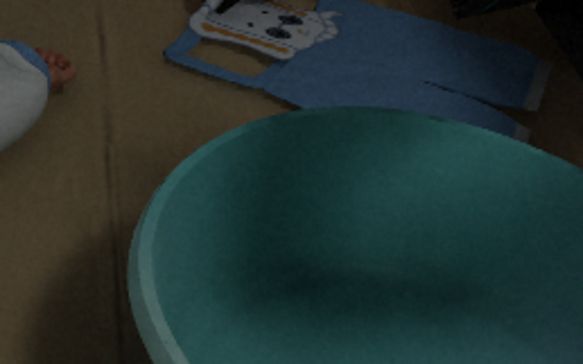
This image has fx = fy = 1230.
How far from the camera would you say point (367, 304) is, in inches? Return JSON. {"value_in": 28.6}
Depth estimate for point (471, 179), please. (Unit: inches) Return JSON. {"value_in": 29.0}
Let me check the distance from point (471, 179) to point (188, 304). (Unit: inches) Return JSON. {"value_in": 7.6}
